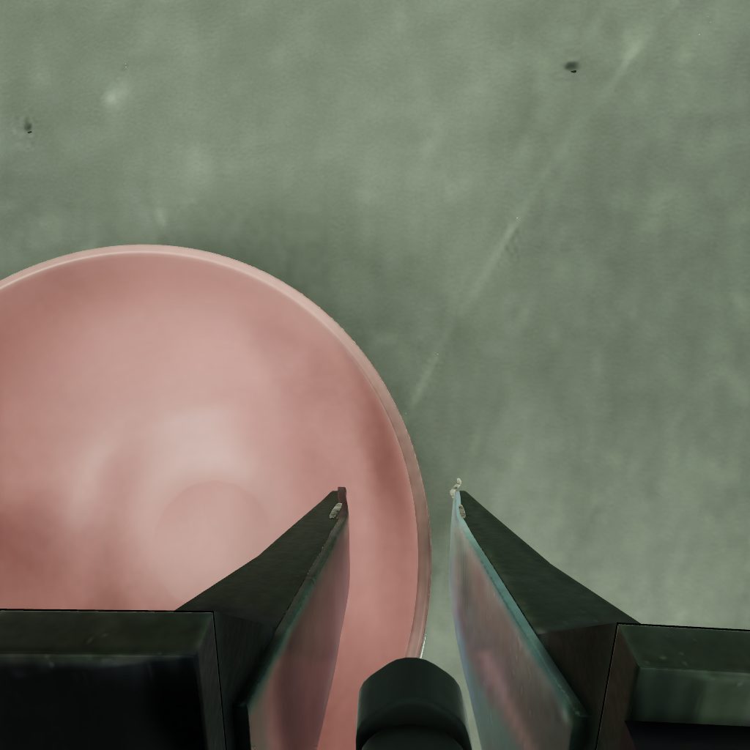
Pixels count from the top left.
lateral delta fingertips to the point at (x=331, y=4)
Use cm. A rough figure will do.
The lateral shift required before the jaws line up with the point at (x=331, y=4) is 3 cm to the left.
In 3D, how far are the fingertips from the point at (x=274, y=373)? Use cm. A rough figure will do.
The point at (x=274, y=373) lies roughly 7 cm from the fingertips.
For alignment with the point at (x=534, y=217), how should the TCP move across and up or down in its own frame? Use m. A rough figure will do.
The in-plane displacement from the gripper axis to the point at (x=534, y=217) amounts to 0.05 m to the right and 0.05 m up.
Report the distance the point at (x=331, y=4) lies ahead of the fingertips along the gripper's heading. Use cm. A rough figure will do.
The forward offset of the point at (x=331, y=4) from the gripper's fingertips along the gripper's axis is 17 cm.
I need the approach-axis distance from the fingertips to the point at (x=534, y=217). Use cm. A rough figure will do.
The fingertips would draw even with the point at (x=534, y=217) after a forward move of 11 cm.
